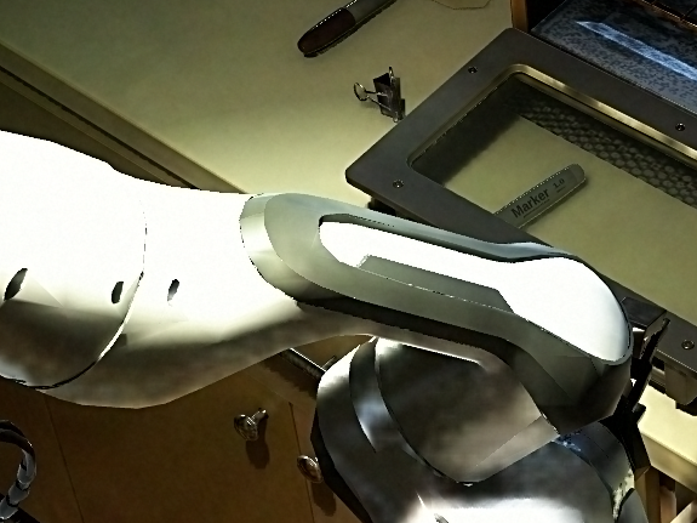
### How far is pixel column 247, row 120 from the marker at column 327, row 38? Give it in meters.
0.10 m

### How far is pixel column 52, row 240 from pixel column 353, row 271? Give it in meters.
0.16 m

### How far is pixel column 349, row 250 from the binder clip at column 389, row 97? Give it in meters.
0.77 m

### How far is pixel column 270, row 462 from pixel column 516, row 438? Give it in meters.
0.95 m

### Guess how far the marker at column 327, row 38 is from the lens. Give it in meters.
2.05 m

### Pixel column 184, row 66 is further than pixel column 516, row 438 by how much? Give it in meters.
0.76 m

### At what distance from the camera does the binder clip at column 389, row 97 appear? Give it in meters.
1.97 m

